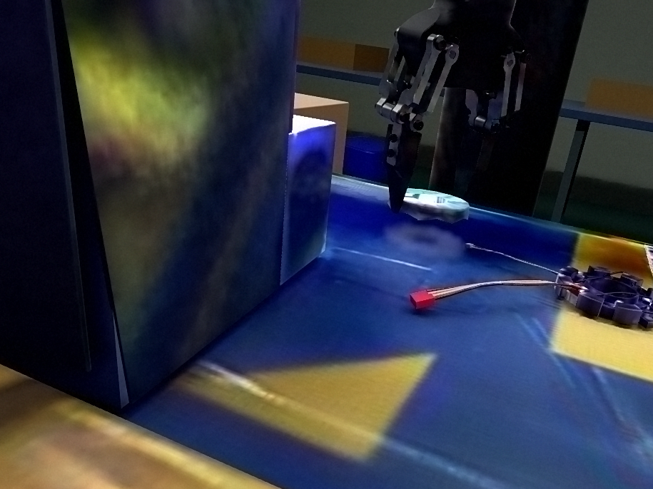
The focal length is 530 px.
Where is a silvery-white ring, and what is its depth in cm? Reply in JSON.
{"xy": [442, 209], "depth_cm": 36.6}
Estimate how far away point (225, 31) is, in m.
0.176
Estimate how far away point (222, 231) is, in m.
0.203
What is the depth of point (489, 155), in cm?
39.2
